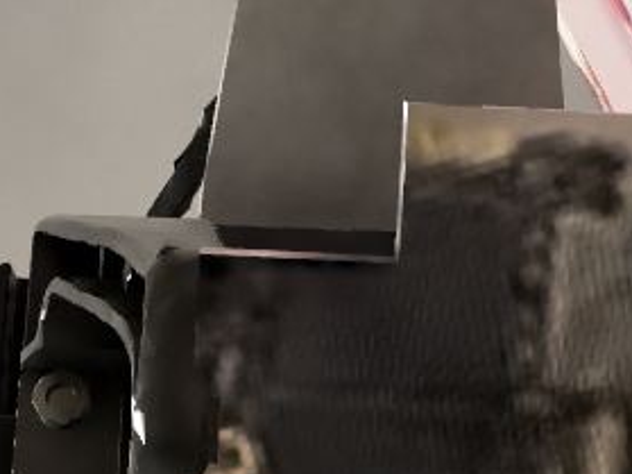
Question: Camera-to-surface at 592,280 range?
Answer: The depth is 10.4 centimetres.

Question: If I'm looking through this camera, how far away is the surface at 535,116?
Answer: That's 10.2 centimetres.

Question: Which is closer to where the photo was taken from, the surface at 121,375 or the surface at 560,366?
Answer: The closer one is the surface at 560,366.

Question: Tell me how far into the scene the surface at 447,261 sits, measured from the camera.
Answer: Maybe 10.3 centimetres.

